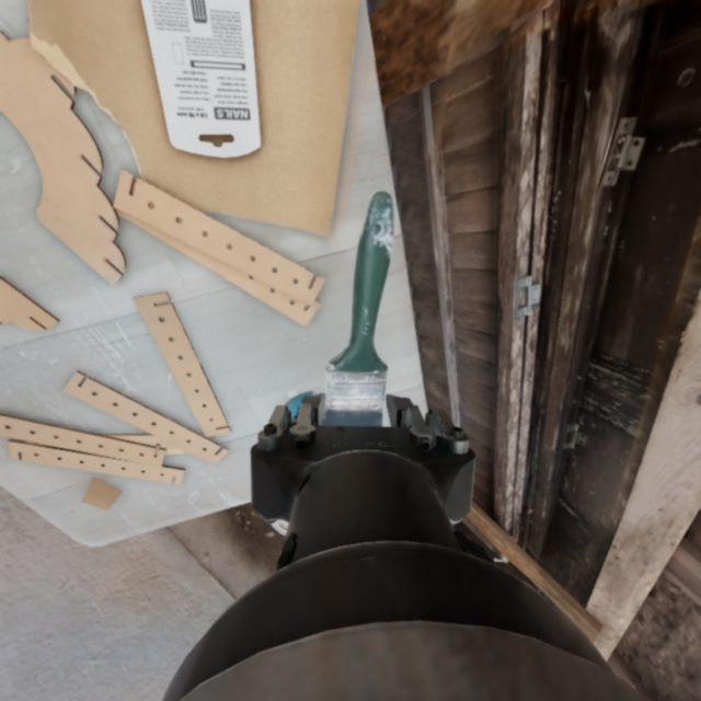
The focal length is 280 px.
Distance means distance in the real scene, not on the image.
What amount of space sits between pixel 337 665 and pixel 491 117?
25.34 inches

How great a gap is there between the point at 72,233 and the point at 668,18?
0.690 meters

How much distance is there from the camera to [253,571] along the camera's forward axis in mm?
1539

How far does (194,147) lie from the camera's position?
0.235 meters

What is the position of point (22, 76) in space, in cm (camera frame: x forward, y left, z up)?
(20.9, 24.4, 20.4)

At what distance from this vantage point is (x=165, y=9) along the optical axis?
19.8cm

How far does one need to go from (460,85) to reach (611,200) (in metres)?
0.310

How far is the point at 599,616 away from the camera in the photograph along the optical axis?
2.347ft

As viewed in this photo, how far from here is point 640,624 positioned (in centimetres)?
68.7

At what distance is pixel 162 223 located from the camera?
0.859 feet

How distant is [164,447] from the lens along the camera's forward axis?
1.263 ft

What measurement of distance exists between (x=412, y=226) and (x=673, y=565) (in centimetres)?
88.3

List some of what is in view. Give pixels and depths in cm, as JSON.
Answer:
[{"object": "brown holed strip", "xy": [140, 421], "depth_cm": 35.8}, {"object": "white blister card pack", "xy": [198, 52], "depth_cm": 21.0}, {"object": "green handled paint brush", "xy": [366, 379], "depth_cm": 21.9}]

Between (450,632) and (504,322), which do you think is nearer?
(450,632)

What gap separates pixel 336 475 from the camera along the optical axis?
79 mm

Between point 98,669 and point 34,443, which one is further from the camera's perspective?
point 98,669

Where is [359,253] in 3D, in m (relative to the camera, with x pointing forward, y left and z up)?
(0.178, -0.006, 0.061)

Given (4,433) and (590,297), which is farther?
(590,297)
